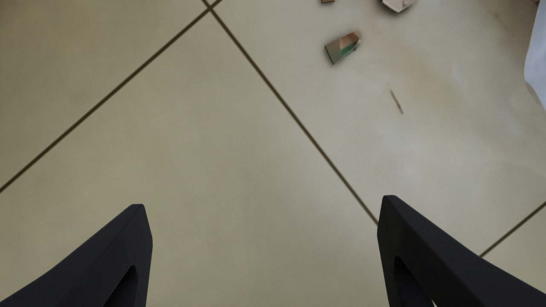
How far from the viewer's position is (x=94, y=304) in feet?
0.255

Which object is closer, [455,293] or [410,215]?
[455,293]

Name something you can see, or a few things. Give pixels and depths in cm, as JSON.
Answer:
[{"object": "scrap", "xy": [343, 47], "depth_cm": 46.6}]

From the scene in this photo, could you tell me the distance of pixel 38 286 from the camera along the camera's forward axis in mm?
71

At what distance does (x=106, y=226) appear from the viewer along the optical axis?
93 millimetres

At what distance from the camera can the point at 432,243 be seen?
81 mm

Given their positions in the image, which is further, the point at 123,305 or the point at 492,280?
the point at 123,305

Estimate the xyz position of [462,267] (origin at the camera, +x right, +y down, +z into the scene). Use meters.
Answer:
(0.031, 0.019, 0.073)

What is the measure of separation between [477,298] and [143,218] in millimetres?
75

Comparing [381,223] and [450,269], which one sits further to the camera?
[381,223]

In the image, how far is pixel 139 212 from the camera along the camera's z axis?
0.339ft

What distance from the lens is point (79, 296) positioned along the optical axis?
0.236 feet

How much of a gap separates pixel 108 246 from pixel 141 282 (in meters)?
0.022

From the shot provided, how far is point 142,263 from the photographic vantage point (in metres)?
0.104

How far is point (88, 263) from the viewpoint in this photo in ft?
0.255

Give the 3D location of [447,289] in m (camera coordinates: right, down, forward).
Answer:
(0.029, 0.023, 0.073)
